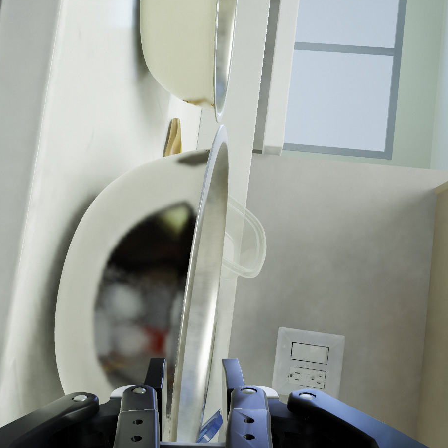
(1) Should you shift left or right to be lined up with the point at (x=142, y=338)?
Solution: Left.
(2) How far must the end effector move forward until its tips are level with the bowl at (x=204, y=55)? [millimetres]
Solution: ~209 mm.
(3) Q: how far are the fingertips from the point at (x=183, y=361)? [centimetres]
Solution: ~2.9 cm.
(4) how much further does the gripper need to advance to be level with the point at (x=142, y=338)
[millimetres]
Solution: ~44 mm.
